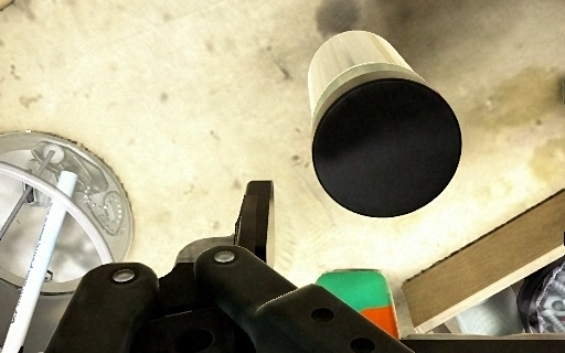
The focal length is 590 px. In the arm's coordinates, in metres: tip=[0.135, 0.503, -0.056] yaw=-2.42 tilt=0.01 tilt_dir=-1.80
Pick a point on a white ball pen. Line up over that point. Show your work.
White ball pen: at (23, 316)
Spot straight below the gripper: (393, 154)
Offset right in the picture ~ -0.164 m
Offset up in the picture ~ -0.102 m
Picture right, in the arm's axes = (cos(yaw), sin(yaw)) = (cos(-2.42), sin(-2.42)) = (-0.751, -0.661)
Picture up, in the arm's axes = (-sin(yaw), cos(yaw)) = (0.661, -0.751)
Move = offset right * picture right + offset up * picture up = -0.164 * (-0.751, -0.661) + (-0.102) * (0.661, -0.751) = (0.056, 0.185) m
New position = tip + move = (0.135, 0.503) + (0.056, 0.185) = (0.191, 0.688) m
Distance to move = sqrt(0.056**2 + 0.185**2) = 0.193 m
Already lined up (within 0.02 m)? 0.193 >= 0.02, so no
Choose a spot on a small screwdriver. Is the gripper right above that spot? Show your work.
Small screwdriver: at (11, 218)
Spot straight below the gripper: (393, 154)
Offset right in the picture ~ -0.173 m
Offset up in the picture ~ -0.061 m
Picture right, in the arm's axes = (cos(yaw), sin(yaw)) = (cos(-2.42), sin(-2.42)) = (-0.751, -0.661)
Picture up, in the arm's axes = (-sin(yaw), cos(yaw)) = (0.661, -0.751)
Move = offset right * picture right + offset up * picture up = -0.173 * (-0.751, -0.661) + (-0.061) * (0.661, -0.751) = (0.090, 0.160) m
New position = tip + move = (0.135, 0.503) + (0.090, 0.160) = (0.225, 0.663) m
Distance to move = sqrt(0.090**2 + 0.160**2) = 0.184 m
Lined up (within 0.02 m)? 0.184 >= 0.02, so no
